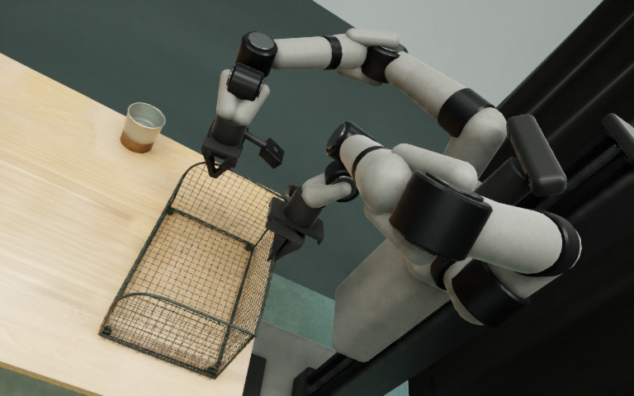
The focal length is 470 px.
Operator: What depth would a depth sensor at the camera report for the black wire basket at column 106, row 333? Round it.
Robot: 29 inches
Operator: Check if the silver steel cup at column 149, row 122 is closer to camera than the spot at column 333, row 294. Return a boolean.
Robot: true
Operator: Which sits closer to the camera, the spot at column 20, row 7 or the spot at column 439, row 80, in this frame?
Robot: the spot at column 439, row 80
Operator: Give the 3D distance separating the spot at column 45, row 66 and the silver steel cup at column 149, row 122. Round it.
Robot: 46 inches
Operator: The spot at column 447, row 86 is it farther from camera than the spot at column 45, row 66? Return a boolean.
Robot: false
Operator: How far does the camera sit from the spot at column 274, row 261? Round it.
Robot: 31 inches
Operator: Need depth of the spot at column 279, row 67 from the camera. Round it.
Robot: 33 inches
